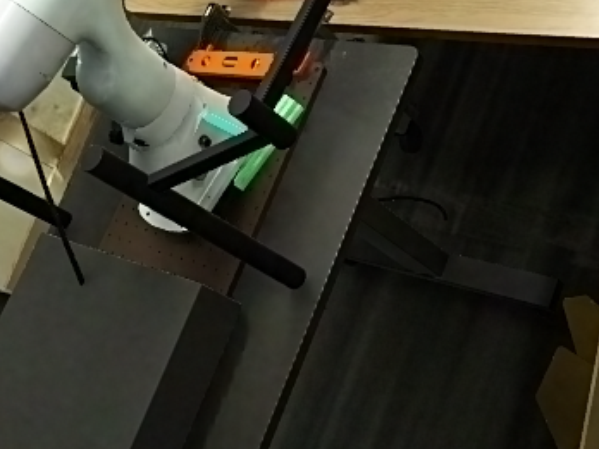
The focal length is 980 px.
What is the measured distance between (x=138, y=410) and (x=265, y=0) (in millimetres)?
729

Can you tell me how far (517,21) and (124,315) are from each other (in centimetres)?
66.7

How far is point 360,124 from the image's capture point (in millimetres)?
1354

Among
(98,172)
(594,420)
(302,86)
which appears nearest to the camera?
(98,172)

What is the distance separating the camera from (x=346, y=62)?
1418mm

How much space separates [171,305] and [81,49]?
36.1 cm

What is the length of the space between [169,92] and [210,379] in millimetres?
391

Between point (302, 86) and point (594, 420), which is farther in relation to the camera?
point (302, 86)

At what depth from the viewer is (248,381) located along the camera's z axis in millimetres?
1295

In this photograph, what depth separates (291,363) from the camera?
1.264m

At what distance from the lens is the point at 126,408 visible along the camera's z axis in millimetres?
1279

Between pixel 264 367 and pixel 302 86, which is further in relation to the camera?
pixel 302 86

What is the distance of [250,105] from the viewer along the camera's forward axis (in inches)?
37.77

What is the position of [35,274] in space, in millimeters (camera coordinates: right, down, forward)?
(-400, 74, 1504)

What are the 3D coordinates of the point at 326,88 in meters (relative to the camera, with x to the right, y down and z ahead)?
(0.039, -0.200, 1.422)

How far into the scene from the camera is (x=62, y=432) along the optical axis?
52.41 inches

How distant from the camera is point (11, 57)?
1.174 meters

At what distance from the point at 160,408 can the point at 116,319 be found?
6.04 inches

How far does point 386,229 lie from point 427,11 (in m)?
0.510

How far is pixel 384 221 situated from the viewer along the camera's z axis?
5.876 ft

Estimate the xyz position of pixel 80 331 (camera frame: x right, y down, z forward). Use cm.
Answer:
(-30.6, 14.8, 139.2)

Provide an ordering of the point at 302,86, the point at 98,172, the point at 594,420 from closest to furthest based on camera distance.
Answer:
the point at 98,172 < the point at 594,420 < the point at 302,86
